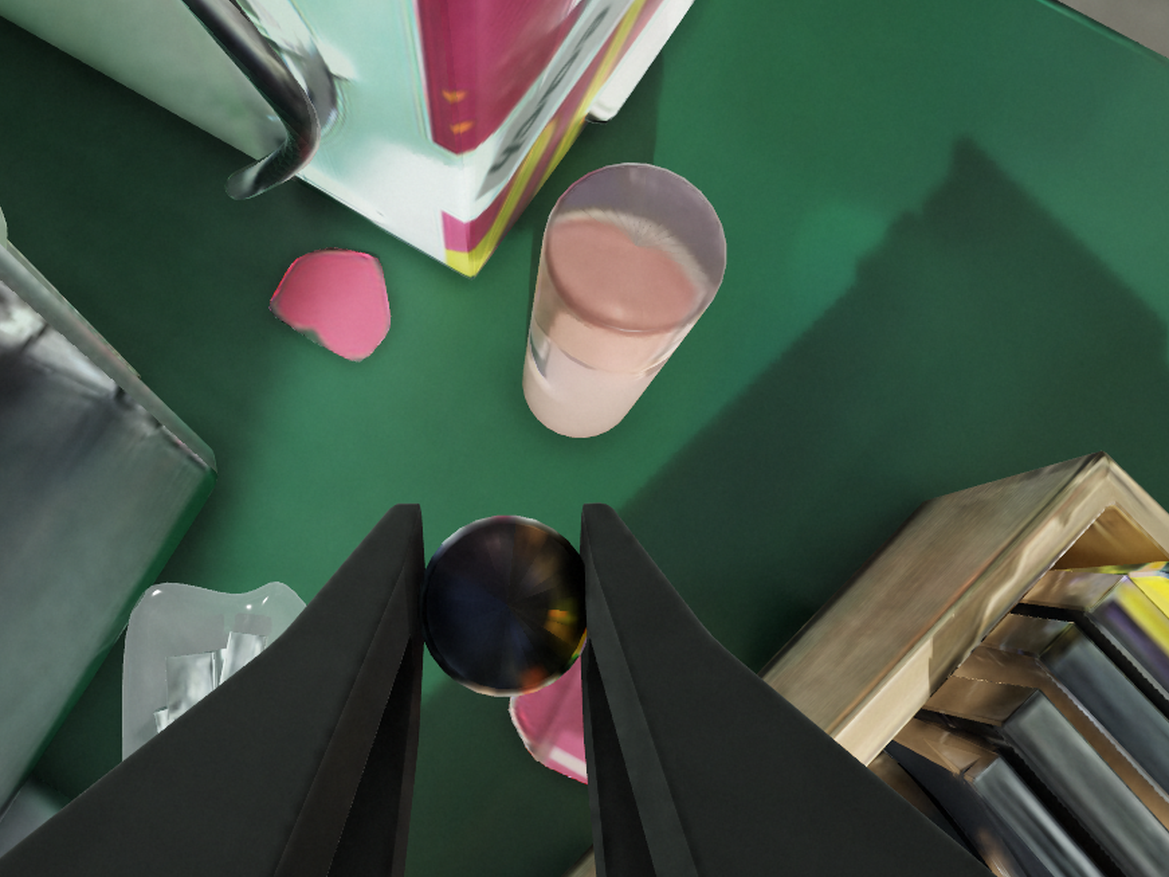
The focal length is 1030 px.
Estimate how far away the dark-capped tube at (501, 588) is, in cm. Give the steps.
Actual size: about 1.8 cm
Opposite edges: (501, 515), (501, 697)
Size in the image = 697 - 515 = 182 px
Distance from the camera = focal length * actual size / size in the image = 1030 * 1.8 / 182 = 10.2 cm
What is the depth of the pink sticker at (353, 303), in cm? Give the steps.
Actual size: about 3.7 cm
Opposite edges: (287, 271), (390, 322)
Size in the image = sqrt((390 - 287)^2 + (322 - 271)^2) = 115 px
Distance from the camera = focal length * actual size / size in the image = 1030 * 3.7 / 115 = 33.1 cm
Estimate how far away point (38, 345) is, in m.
0.18
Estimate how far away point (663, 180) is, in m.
0.20
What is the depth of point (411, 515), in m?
0.11
